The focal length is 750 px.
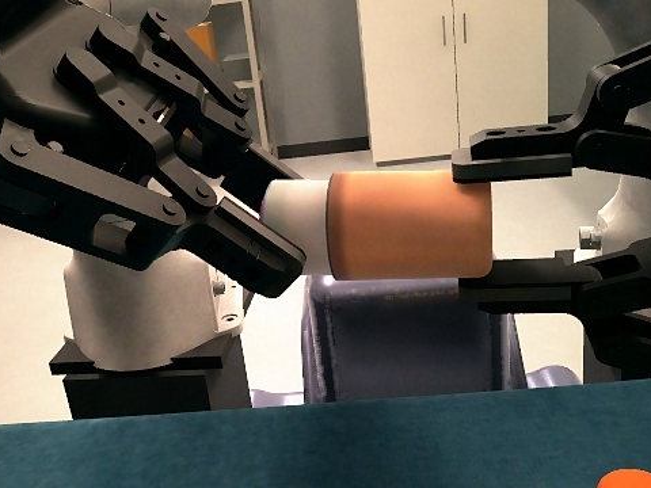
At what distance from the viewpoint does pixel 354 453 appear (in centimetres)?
54.6

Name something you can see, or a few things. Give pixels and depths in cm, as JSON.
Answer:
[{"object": "white cylinder", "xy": [294, 216], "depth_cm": 26.4}, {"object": "peach cylinder", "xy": [369, 241], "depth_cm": 25.8}]

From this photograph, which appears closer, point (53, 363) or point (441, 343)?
point (53, 363)

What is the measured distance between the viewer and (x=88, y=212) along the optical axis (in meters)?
0.220

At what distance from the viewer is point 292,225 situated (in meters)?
0.264

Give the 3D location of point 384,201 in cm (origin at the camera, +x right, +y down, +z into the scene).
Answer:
(2.0, -1.5, 25.7)

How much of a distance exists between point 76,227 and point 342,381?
61.2 centimetres

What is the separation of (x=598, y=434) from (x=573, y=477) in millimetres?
53

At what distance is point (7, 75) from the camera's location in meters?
0.226

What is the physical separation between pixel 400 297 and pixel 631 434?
28.4cm

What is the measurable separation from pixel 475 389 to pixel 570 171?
1.962 ft

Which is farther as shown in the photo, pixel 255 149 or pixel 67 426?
pixel 67 426

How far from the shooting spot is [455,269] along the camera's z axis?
259 mm

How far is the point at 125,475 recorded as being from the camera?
54.7 centimetres

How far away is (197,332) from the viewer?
0.706m

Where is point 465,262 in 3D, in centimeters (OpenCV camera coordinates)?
(4.7, 0.6, 25.5)

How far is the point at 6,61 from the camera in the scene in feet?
0.755

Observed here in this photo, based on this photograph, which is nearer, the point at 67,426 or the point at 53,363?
the point at 67,426
